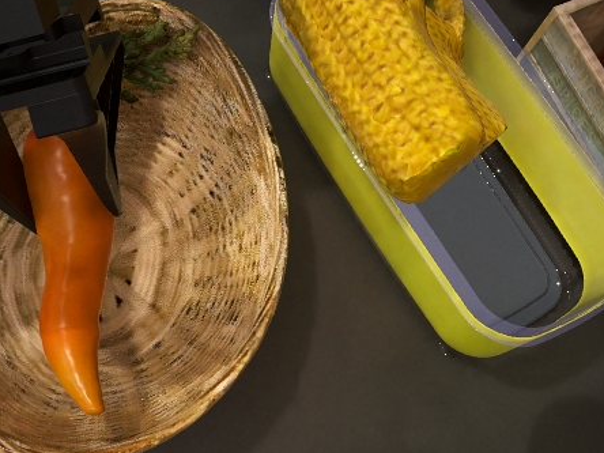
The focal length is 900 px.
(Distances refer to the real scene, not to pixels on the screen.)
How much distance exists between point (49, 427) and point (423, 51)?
238mm

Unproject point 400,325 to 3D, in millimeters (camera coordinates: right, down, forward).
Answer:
(54, 54, 490)

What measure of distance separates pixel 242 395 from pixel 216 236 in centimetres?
8.3

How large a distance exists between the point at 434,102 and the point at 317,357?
0.495ft

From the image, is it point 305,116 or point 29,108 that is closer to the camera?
point 29,108

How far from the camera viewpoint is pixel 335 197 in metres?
0.514

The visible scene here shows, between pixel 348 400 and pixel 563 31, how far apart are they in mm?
229

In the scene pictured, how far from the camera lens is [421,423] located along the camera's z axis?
1.542 feet

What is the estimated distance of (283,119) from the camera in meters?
0.529

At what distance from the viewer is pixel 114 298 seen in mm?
457

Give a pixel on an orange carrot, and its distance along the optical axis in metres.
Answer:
(78, 298), 0.362 metres

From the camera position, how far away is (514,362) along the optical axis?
0.495 meters

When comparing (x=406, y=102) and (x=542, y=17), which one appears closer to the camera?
(x=406, y=102)

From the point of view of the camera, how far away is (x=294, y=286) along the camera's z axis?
19.17 inches

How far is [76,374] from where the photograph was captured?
0.346 m

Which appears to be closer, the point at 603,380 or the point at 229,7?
the point at 603,380

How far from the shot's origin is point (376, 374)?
47.6 cm

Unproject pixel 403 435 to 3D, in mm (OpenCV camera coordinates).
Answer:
(52, 108, 465)
